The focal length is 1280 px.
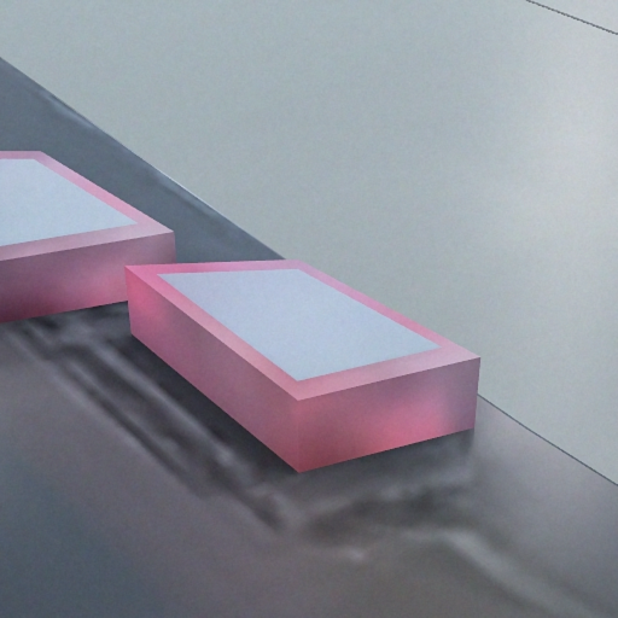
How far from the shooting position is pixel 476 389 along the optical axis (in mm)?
421

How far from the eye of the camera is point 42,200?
1.647 feet

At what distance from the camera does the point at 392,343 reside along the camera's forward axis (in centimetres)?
41.9

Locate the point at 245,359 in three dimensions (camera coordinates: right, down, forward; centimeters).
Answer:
(-2.0, 1.6, 41.3)

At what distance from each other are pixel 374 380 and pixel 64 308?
0.143 meters

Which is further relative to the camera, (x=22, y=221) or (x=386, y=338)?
(x=22, y=221)

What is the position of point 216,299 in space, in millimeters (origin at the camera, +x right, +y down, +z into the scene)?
(-32, -3, 440)

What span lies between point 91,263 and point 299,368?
112 mm

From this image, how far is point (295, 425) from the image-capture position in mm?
403

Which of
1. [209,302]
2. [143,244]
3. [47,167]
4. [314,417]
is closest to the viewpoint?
[314,417]

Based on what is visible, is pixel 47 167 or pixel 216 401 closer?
pixel 216 401

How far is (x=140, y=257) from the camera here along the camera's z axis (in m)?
0.485

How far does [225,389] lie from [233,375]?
0.034 feet

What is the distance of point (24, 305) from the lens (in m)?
0.481

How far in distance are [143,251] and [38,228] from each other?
0.134 ft

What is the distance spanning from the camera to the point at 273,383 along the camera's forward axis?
0.404 m

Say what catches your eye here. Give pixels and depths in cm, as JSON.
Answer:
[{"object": "pink box", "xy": [355, 360], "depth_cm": 41.2}]

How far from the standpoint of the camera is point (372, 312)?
0.434 metres
